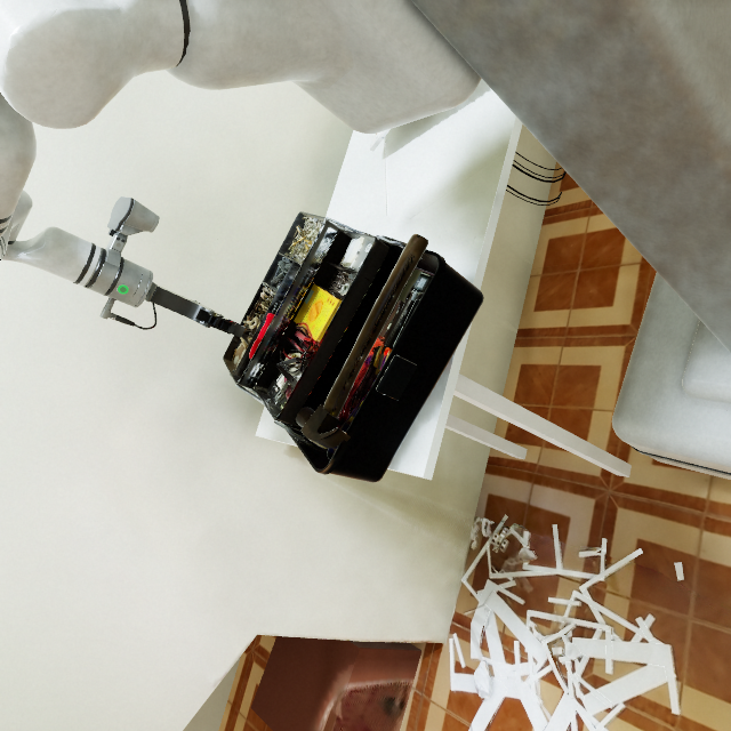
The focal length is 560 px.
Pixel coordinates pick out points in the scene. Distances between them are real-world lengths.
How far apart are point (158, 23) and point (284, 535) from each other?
995mm

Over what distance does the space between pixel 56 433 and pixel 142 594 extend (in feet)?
1.08

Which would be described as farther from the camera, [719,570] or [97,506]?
[719,570]

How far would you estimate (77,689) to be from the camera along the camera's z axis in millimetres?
927

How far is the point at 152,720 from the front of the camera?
1.01 meters

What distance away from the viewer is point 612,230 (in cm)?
157.5

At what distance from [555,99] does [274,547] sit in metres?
0.99

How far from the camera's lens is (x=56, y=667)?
90.7 centimetres

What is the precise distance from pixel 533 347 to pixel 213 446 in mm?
990

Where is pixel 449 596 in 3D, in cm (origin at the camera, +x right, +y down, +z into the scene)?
(23.0, 63.3, 152.0)

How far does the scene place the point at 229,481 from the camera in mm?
1097

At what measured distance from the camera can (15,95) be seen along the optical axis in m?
0.34

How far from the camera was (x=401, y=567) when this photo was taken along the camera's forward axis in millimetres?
1403

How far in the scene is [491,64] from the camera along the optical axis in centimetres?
46.1

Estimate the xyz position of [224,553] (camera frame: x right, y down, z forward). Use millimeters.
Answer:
(-278, 370, 1093)

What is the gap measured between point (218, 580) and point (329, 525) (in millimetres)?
273

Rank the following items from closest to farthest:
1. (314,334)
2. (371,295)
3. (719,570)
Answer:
(314,334) → (371,295) → (719,570)

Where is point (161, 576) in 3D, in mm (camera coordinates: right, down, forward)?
(-372, 385, 1015)

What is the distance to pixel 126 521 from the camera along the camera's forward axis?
0.97 m

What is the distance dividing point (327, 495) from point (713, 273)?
34.23 inches

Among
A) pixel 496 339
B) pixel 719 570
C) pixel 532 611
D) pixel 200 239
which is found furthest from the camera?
pixel 496 339

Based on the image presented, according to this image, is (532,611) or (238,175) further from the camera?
(532,611)

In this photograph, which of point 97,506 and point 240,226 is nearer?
point 97,506
